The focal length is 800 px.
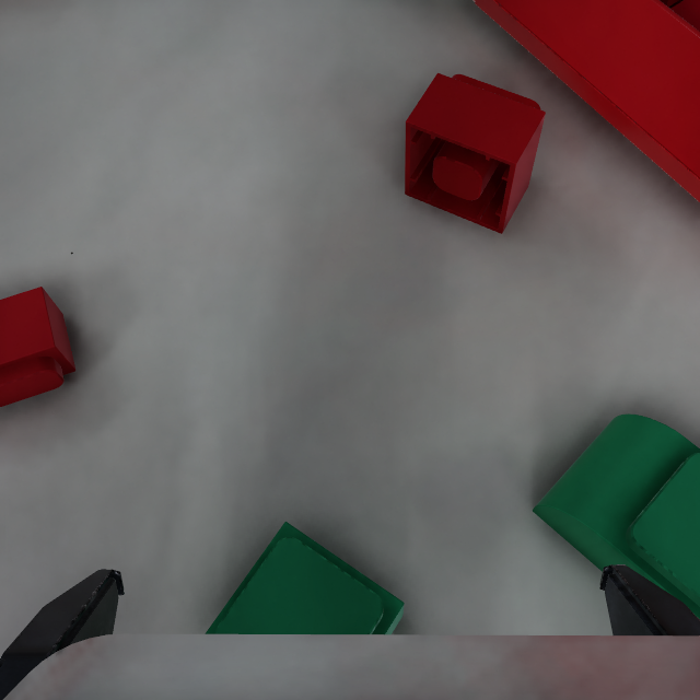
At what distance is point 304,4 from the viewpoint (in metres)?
0.27

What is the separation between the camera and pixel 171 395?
0.21 m

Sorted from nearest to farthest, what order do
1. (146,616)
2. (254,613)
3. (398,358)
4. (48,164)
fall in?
1. (254,613)
2. (146,616)
3. (398,358)
4. (48,164)

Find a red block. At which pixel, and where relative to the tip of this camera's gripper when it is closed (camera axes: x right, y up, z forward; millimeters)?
(457, 135), offset (26, 97, 62)

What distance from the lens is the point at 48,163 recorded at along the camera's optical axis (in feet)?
0.80

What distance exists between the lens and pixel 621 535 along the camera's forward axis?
170 mm

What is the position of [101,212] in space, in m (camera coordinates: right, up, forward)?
(-0.073, 0.040, 0.236)

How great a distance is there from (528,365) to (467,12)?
12.9 centimetres

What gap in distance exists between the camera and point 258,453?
0.20m

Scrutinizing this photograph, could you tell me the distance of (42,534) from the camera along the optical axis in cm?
19.5

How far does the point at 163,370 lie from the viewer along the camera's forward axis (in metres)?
0.21

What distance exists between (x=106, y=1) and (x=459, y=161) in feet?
0.48

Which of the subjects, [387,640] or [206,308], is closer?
[387,640]

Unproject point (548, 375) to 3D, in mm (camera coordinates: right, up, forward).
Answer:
(51, -7, 207)

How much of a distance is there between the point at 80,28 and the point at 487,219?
0.15 meters

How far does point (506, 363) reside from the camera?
20.9 cm

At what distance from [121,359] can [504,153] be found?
113 millimetres

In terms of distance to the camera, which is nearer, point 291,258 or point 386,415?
point 386,415
